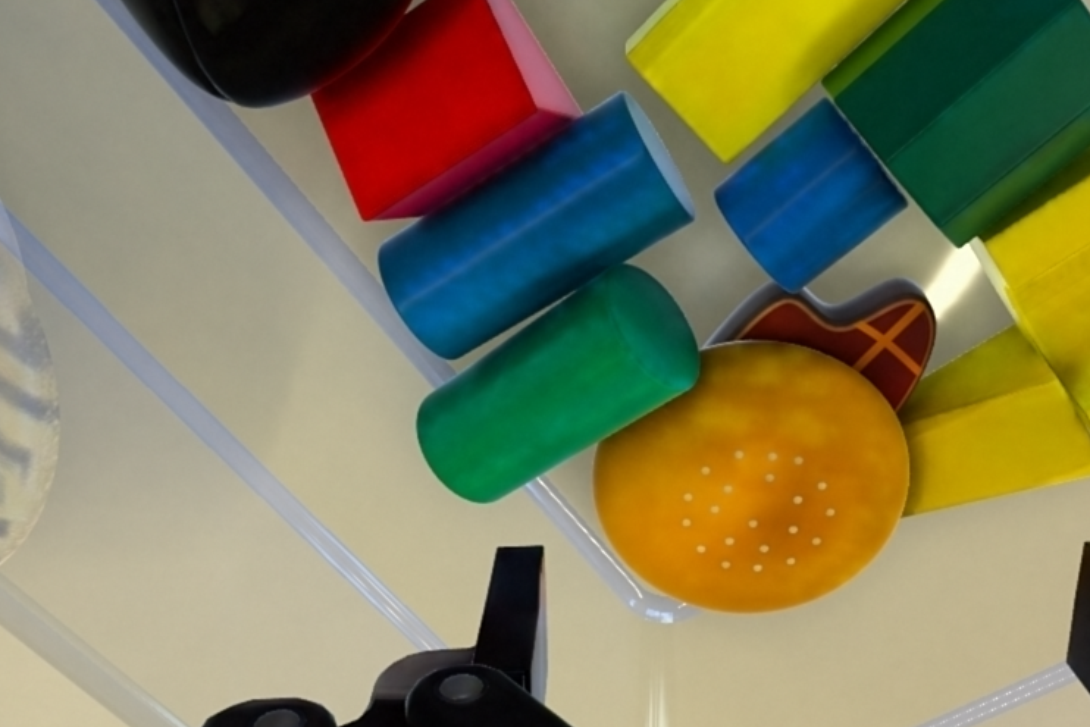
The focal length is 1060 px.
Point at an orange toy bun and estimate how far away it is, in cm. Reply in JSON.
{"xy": [811, 513], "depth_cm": 23.3}
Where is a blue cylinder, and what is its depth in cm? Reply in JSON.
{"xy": [431, 278], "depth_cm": 21.1}
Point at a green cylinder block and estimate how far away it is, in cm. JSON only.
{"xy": [570, 378], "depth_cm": 21.1}
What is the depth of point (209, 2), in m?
0.162
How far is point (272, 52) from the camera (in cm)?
17.0
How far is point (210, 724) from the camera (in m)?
0.108
